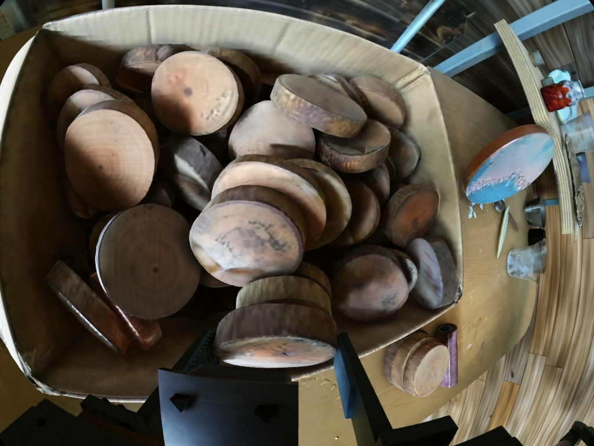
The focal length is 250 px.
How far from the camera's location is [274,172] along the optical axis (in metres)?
0.142

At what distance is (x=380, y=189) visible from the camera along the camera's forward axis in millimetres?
222

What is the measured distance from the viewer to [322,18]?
0.346 meters

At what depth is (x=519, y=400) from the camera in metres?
0.544

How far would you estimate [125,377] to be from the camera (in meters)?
0.120

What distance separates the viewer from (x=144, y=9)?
111mm

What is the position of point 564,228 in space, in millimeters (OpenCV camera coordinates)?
(430, 9, 242)

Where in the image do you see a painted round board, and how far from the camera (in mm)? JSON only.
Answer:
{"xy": [509, 176], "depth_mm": 287}

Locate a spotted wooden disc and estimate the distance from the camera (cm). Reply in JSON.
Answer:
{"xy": [254, 240], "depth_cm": 14.6}

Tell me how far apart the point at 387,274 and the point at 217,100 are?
0.613 feet

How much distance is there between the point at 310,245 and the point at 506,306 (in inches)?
22.92

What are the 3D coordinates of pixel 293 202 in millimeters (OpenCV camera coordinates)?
(-2, -12, 149)

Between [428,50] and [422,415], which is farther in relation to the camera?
[428,50]

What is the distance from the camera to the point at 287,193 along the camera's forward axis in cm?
14.9

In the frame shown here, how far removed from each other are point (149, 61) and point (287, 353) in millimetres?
224

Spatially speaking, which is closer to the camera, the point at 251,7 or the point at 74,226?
the point at 74,226

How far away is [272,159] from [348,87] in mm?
128

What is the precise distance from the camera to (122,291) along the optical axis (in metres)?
0.117

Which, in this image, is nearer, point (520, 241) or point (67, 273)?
point (67, 273)
